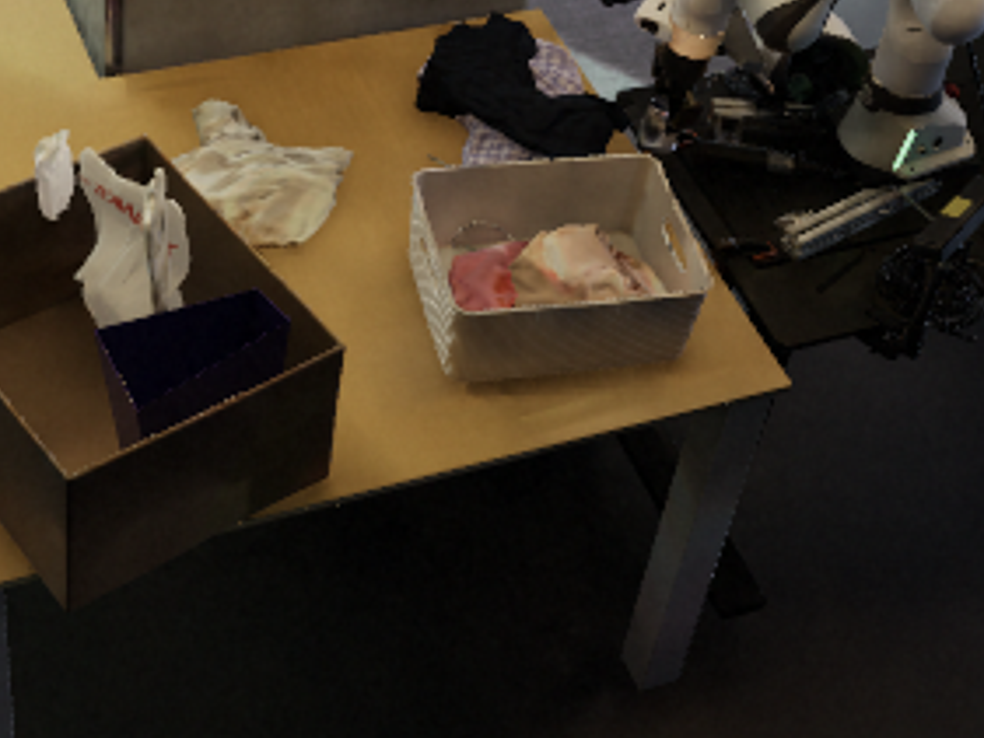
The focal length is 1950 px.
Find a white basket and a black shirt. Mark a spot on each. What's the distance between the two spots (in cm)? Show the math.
White basket: at (611, 197), depth ≈ 296.0 cm
Black shirt: at (499, 57), depth ≈ 314.1 cm
Difference across the image ≈ 28.5 cm
Depth difference = 314.1 − 296.0 = 18.1 cm
Straight-line distance = √(difference across the image² + depth difference²) = √(28.5² + 18.1²) = 33.8 cm
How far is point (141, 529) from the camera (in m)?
2.392
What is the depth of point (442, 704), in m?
3.303
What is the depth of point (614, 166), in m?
2.915
